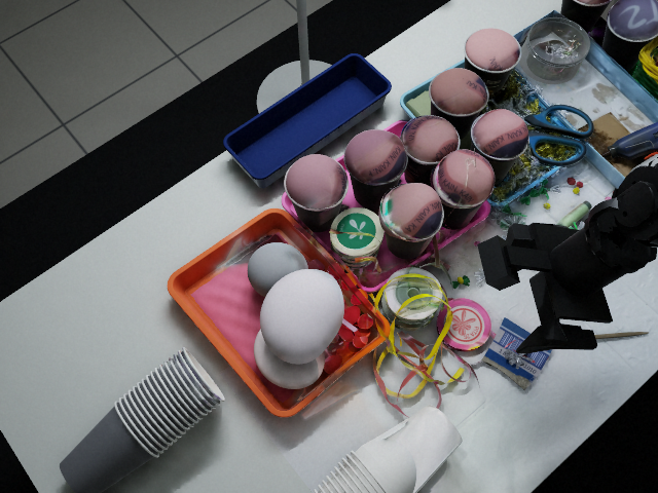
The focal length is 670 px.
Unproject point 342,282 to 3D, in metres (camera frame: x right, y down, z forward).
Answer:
(0.018, 0.046, 0.840)

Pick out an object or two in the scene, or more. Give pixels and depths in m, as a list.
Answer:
- dark blue tray (275, 126): 0.974 m
- orange tray (212, 263): 0.868 m
- cup (312, 184): 0.805 m
- green label ribbon roll (350, 226): 0.841 m

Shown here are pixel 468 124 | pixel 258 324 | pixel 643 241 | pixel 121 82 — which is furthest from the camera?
pixel 121 82

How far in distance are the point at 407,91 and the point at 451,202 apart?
0.236m

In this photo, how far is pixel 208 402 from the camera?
74.4 centimetres

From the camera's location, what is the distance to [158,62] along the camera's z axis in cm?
153.4

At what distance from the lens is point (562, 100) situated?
99.6 cm

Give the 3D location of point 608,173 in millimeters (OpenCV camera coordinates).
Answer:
(387, -102, 923)

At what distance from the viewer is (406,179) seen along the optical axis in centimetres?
92.5

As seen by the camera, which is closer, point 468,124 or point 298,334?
point 298,334

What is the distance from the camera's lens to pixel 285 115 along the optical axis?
973 mm

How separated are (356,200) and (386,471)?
37.5cm

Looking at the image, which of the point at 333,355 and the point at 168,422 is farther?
the point at 333,355

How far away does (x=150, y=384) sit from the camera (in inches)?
28.95

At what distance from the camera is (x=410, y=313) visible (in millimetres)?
813

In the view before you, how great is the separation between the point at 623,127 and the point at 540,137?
0.449 feet

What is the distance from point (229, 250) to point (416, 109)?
0.343 meters

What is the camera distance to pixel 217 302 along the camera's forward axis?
2.803ft
